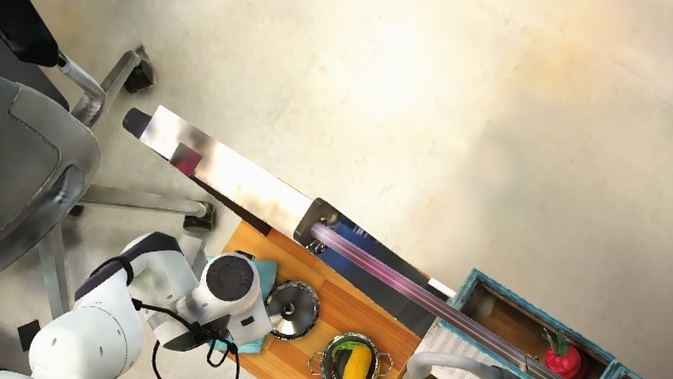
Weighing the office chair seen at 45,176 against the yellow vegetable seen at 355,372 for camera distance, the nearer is the yellow vegetable.
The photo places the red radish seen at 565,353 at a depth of 2.66 m.
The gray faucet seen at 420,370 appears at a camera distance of 2.77 m.
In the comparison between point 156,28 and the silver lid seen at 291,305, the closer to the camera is the silver lid seen at 291,305.
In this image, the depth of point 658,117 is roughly 3.52 m.
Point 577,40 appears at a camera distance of 3.63 m.
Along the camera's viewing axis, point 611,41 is 3.60 m out.
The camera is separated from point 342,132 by 3.79 m.
